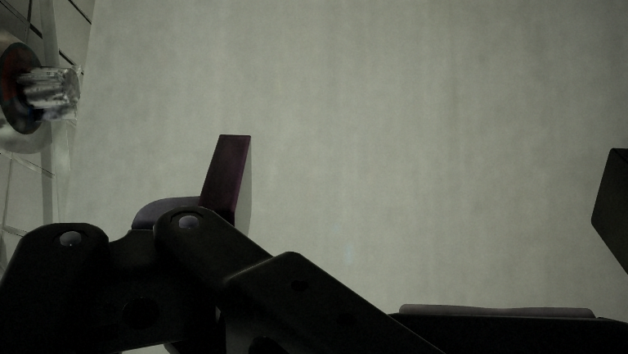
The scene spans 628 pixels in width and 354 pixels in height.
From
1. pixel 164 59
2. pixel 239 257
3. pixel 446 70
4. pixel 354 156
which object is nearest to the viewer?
pixel 239 257

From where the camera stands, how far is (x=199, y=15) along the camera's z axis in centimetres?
28.6

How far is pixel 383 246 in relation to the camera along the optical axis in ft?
1.024

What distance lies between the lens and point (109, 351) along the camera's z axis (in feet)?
0.371

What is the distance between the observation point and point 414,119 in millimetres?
339

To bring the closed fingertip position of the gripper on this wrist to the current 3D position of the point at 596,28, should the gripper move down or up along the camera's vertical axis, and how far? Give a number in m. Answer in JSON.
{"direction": "up", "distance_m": 0.056}

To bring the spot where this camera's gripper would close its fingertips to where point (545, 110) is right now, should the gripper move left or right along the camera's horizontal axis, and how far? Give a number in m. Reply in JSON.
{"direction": "right", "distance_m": 0.076}

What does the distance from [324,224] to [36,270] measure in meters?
0.195

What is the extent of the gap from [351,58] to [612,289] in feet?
0.509

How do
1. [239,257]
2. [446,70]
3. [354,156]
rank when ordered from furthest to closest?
[446,70] > [354,156] > [239,257]

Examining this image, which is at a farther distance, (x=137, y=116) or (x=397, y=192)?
(x=397, y=192)

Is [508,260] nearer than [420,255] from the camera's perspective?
Yes

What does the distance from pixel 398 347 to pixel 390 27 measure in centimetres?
28.3

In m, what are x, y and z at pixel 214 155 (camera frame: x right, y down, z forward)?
(-0.021, -0.005, 0.142)

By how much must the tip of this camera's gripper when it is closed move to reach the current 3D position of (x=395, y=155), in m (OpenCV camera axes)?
(0.014, -0.006, 0.156)

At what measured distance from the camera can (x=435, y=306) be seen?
0.332 feet

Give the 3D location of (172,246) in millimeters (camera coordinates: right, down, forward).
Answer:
(-23, 11, 107)

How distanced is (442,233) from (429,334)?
0.237m

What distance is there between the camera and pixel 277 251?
27.7cm

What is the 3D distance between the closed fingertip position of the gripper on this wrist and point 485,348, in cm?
8.6

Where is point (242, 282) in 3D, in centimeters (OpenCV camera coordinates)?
(-1.0, 1.5, 9.3)

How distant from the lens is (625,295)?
0.249m

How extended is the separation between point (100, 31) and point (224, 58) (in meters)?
0.090

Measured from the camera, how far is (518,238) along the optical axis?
0.974 ft

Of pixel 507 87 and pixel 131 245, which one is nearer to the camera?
pixel 131 245

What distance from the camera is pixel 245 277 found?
93 mm
